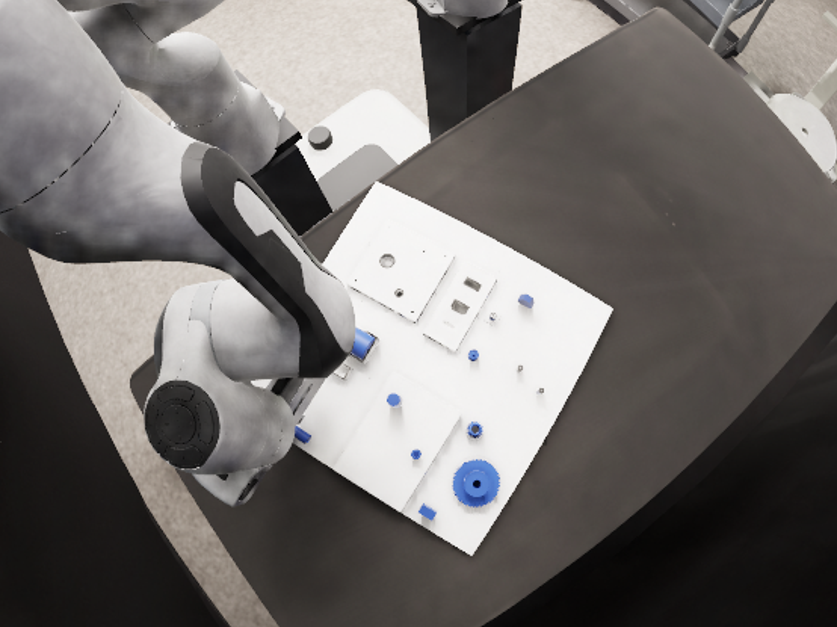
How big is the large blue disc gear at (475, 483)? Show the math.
True size ≈ 6.2 cm
Endpoints: (475, 459), (475, 507)
Apparent size = 507 - 459 = 48 px
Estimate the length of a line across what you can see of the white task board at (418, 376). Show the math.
True size ≈ 38.1 cm
Endpoints: (356, 483), (497, 241)
Apparent size = √((497 - 356)² + (483 - 241)²) = 280 px
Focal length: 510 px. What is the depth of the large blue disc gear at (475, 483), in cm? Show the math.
Distance = focal length · true size / apparent size = 510 · 6.2 / 48 = 65.9 cm
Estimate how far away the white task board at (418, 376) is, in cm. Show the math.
Distance = focal length · true size / apparent size = 510 · 38.1 / 280 = 69.4 cm
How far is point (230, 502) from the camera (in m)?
0.53
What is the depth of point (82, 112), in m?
0.20
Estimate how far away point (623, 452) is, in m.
0.61
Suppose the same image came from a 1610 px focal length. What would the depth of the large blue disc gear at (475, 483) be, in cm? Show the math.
Distance = focal length · true size / apparent size = 1610 · 6.2 / 48 = 208.0 cm
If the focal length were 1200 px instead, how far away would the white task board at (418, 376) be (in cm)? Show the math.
Distance = focal length · true size / apparent size = 1200 · 38.1 / 280 = 163.3 cm
